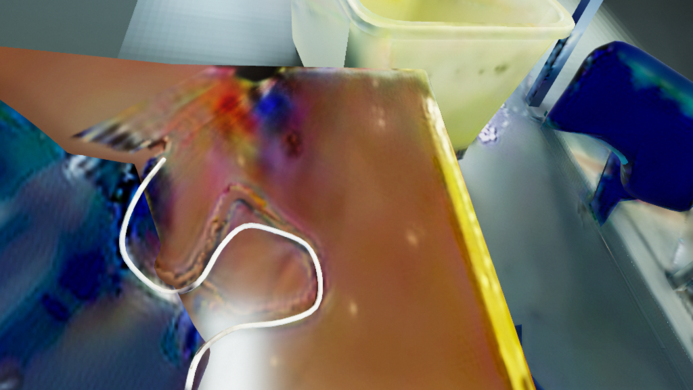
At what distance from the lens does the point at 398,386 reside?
1.429ft

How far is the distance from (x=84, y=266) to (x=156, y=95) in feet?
0.894

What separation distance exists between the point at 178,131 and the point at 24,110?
0.171m

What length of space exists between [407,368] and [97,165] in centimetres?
36.4

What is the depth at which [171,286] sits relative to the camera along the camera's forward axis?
44.1 cm

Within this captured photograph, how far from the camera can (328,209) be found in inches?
21.84

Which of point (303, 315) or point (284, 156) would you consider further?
point (284, 156)

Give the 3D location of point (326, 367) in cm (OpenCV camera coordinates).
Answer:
(-1.8, 15.2, 43.5)

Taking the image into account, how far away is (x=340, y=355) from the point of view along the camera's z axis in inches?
17.50

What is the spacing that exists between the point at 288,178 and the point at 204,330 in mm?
205

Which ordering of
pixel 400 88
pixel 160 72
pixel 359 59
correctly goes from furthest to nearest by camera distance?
1. pixel 359 59
2. pixel 400 88
3. pixel 160 72

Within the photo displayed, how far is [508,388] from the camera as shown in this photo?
17.91 inches

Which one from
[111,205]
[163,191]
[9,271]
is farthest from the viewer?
[163,191]

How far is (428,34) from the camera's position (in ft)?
4.168

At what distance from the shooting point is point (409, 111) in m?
0.705

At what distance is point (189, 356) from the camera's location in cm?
39.8

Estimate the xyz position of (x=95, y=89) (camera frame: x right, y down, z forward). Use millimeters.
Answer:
(-311, -131, 610)

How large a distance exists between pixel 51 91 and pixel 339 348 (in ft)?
1.511

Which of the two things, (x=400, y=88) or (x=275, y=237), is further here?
(x=400, y=88)

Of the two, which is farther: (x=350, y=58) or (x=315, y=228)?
(x=350, y=58)

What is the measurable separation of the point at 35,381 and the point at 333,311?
0.801 feet

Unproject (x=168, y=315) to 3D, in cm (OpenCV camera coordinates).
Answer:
(-15.1, 10.3, 42.0)

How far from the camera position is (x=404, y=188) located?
600mm
